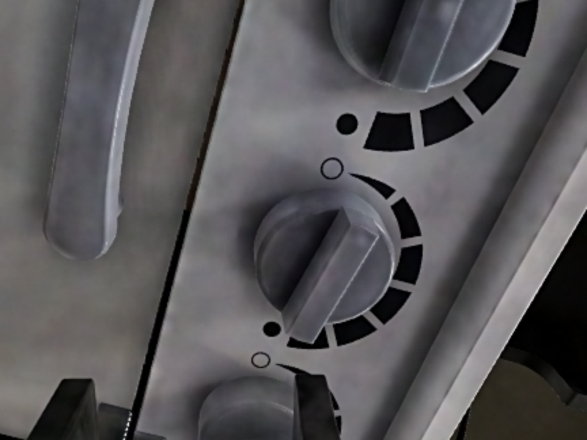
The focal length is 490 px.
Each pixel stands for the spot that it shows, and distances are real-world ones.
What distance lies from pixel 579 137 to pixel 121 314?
0.143 m

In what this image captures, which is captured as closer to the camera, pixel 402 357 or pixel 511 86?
pixel 511 86

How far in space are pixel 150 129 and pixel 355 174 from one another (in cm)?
6.1

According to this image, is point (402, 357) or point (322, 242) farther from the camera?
point (402, 357)

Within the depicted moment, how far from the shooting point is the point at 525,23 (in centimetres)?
13.1

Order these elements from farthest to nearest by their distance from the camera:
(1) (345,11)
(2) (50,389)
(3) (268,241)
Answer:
1. (2) (50,389)
2. (3) (268,241)
3. (1) (345,11)

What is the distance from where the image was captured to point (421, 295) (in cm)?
16.1

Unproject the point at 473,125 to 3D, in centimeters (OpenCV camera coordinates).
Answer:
(4.9, -2.6, 14.1)

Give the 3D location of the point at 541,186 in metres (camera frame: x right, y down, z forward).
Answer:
(0.067, -0.009, 0.141)

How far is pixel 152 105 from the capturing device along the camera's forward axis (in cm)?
13.7

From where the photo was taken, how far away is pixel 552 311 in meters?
0.428

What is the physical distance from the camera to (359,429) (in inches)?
7.15

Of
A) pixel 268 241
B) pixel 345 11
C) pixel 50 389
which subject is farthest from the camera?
pixel 50 389

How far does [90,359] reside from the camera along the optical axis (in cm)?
16.6

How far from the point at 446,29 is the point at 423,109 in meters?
0.031

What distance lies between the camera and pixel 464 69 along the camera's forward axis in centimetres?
12.2

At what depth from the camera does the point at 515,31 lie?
0.132 meters

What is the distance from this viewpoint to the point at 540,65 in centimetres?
13.6

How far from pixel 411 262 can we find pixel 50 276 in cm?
11.6

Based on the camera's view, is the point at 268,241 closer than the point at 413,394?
Yes

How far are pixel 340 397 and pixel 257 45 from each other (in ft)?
0.397

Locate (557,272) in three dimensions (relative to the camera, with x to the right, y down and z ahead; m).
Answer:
(0.218, 0.043, 0.434)
